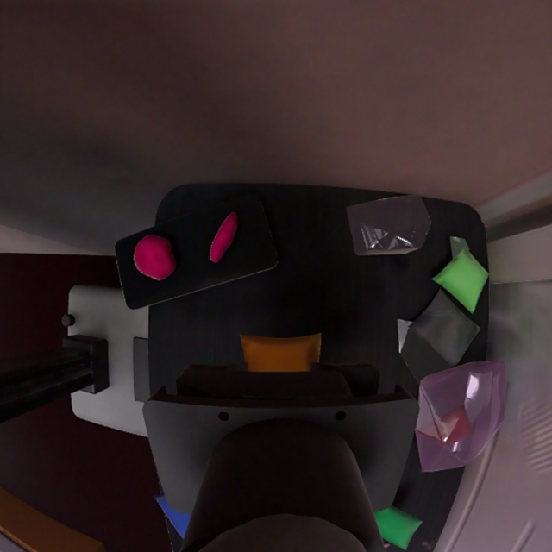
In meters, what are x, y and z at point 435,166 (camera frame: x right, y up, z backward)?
(0.144, 0.099, -0.217)

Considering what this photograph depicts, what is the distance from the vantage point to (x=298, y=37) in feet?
0.341

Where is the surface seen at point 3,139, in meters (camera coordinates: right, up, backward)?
(-0.251, 0.126, -0.154)

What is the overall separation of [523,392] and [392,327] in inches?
6.62

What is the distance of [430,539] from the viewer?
9.39 inches

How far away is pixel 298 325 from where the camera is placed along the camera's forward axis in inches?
10.53

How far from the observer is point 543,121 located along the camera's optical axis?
0.111m

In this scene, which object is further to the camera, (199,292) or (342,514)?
(199,292)

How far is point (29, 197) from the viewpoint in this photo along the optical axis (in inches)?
12.25

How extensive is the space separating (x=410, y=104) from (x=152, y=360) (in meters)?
0.312

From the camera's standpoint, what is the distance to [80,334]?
749mm

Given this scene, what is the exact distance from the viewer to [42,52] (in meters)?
0.084

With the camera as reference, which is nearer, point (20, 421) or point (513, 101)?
point (513, 101)

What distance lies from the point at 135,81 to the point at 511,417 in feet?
1.436

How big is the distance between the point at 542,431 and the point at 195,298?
1.220 feet

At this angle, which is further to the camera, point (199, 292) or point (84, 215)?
point (84, 215)

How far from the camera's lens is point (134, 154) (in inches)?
8.96

